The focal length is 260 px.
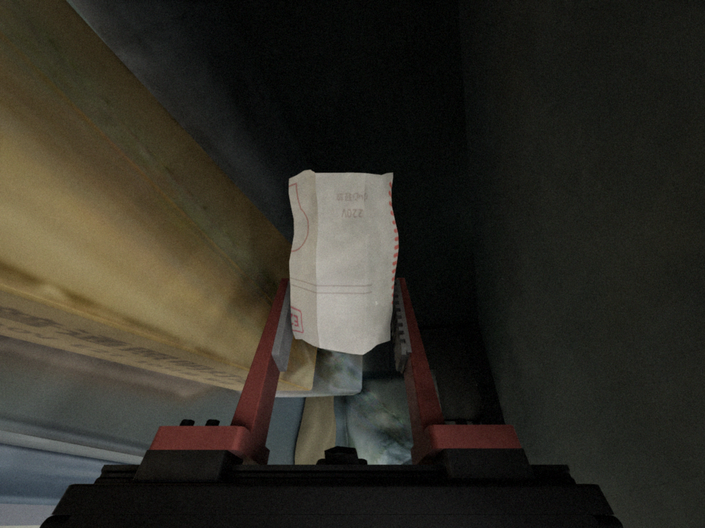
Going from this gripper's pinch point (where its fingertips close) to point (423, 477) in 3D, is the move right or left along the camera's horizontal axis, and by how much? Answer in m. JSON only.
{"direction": "right", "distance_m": 0.025}

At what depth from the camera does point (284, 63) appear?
1.263 ft

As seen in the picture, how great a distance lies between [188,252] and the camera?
143 millimetres

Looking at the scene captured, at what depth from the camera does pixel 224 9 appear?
13.69 inches

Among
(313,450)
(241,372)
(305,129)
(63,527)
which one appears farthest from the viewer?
(305,129)

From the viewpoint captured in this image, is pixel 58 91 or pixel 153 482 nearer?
pixel 153 482

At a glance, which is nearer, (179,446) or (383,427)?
(179,446)

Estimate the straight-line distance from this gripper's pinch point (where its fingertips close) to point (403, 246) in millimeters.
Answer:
507

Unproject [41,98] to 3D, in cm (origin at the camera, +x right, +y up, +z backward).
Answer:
(-11.8, 6.3, -9.8)

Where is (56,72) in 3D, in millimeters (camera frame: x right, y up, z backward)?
(-118, 76, -104)

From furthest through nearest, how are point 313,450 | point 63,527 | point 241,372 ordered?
point 313,450 → point 241,372 → point 63,527

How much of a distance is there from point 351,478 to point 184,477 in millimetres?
46

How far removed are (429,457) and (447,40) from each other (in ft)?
1.51

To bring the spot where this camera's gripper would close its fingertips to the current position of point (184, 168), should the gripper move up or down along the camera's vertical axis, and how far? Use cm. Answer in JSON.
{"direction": "up", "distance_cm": 7.0}

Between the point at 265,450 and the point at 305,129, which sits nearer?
the point at 265,450

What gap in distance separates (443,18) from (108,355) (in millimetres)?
490

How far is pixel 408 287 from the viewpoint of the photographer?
2.432 feet

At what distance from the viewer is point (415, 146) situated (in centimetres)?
45.5

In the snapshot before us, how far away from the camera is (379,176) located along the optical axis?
10.6 centimetres

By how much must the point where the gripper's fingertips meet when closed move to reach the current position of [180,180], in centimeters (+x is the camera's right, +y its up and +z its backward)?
(-9.2, 6.2, -0.5)

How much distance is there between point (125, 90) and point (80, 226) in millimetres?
75

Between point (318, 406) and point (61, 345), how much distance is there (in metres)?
0.30

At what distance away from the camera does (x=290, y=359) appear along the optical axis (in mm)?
211

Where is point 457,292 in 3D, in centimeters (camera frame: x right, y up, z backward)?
(29.9, -8.0, -73.7)

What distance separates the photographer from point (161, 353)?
5.66 inches

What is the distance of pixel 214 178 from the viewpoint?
170 millimetres

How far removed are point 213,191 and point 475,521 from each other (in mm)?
193
